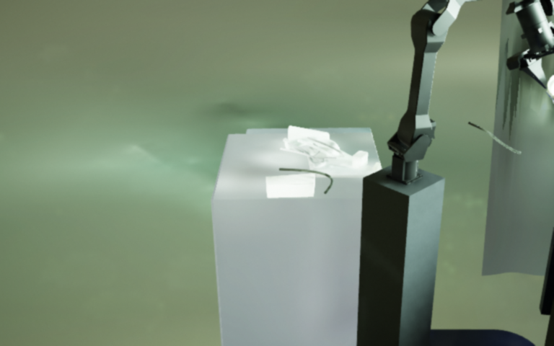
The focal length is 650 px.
Work out whether the spot at pixel x=415, y=220 or the spot at pixel x=553, y=301 is the more distant one. Reply in plain English. The spot at pixel x=415, y=220 is farther.
distance from camera to the spot at pixel x=412, y=222? Use meters. Reply in plain English. The camera is 1.54 metres from the spot at pixel x=412, y=222.
Between the spot at pixel x=405, y=274 and the spot at pixel x=383, y=306, what's the distance? Use meters. Reply in plain English. My estimate is 0.13 metres.
Between the spot at pixel x=553, y=301 and the spot at pixel x=433, y=176, what's the distance? Use meters. Reply in plain English. The distance is about 0.42 metres.
Camera distance of the spot at pixel x=383, y=306? Use meters. Reply in plain English. 1.67 metres, roughly.
Say the depth of the spot at pixel x=433, y=176. Use meters. Reply in plain English. Around 1.59 metres.
Estimate the camera's range to the spot at pixel x=405, y=274. Use meters. Reply in plain English. Roughly 1.59 metres.
In this picture, how far from the camera is the spot at pixel x=545, y=12? Use meters. Reply in plain English. I'd estimate 1.52 metres.
